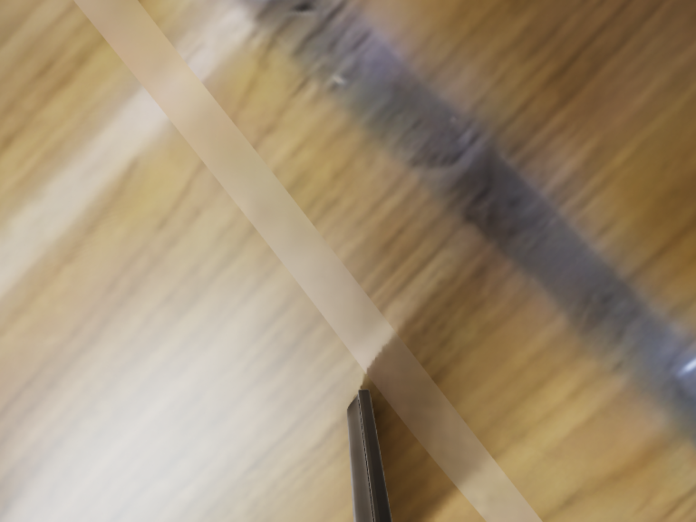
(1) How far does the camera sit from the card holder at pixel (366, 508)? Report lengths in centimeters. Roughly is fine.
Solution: 17 cm.
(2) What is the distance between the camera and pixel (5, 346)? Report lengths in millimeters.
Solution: 234 mm.
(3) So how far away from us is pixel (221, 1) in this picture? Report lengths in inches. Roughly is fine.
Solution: Close to 9 in.
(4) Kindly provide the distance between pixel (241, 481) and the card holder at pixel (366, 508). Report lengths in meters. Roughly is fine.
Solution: The distance is about 0.08 m.
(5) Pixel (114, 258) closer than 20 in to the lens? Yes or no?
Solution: yes
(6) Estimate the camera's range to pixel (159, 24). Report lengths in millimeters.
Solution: Its depth is about 221 mm.
